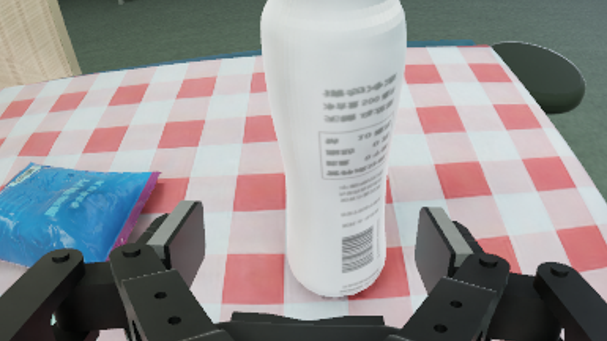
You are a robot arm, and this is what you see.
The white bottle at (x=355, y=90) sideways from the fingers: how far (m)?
right 0.016 m

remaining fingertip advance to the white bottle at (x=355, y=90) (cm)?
2.8 cm

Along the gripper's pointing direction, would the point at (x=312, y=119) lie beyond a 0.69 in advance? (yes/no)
yes

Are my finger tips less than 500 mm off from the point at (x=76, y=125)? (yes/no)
yes

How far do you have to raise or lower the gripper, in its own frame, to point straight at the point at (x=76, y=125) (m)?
down 0.016 m

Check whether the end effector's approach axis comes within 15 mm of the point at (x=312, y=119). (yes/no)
no

